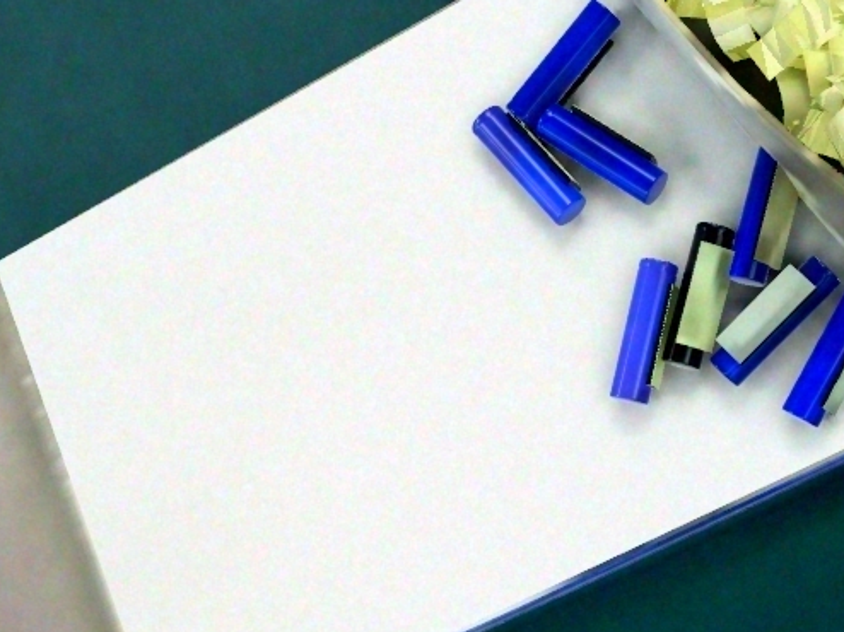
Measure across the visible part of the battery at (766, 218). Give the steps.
Physical span ≈ 2.3 cm
Opposite edges: (741, 212), (790, 224)
Span in pixels = sqrt((790 - 741)^2 + (224 - 212)^2) = 50 px
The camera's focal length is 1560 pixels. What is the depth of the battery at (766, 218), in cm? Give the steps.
Distance from the camera = focal length * physical span / span in pixels = 1560 * 2.3 / 50 = 71.8 cm
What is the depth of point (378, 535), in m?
0.771
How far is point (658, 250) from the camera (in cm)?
74.8
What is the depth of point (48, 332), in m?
0.838
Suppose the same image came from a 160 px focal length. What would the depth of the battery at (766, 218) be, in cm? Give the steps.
Distance from the camera = focal length * physical span / span in pixels = 160 * 2.3 / 50 = 7.4 cm
